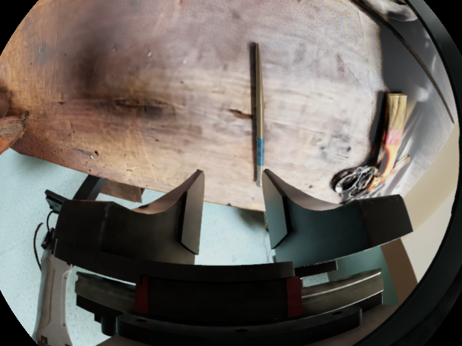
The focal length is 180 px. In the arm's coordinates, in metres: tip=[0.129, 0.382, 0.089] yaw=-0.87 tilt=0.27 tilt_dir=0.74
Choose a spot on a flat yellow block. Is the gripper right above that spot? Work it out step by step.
Flat yellow block: pixel (394, 112)
Going straight down, the gripper lands at: (231, 123)
Error right in the picture ≈ 0.228 m
Error up in the picture ≈ 0.044 m
Picture right, in the arm's axes = (cos(yaw), sin(yaw)) = (cos(-0.87), sin(-0.87)) = (0.645, -0.764)
Picture up, in the arm's axes = (-sin(yaw), cos(yaw)) = (0.764, 0.645)
Move = error right · picture right + error up · picture up = 0.228 · (0.645, -0.764) + 0.044 · (0.764, 0.645) = (0.181, -0.146) m
Target = tip + move = (0.129, 0.382) + (0.181, -0.146) = (0.310, 0.236) m
Distance to move = √(0.181² + (-0.146)²) = 0.233 m
Lined up (within 0.02 m)? 0.233 ≥ 0.02, so no
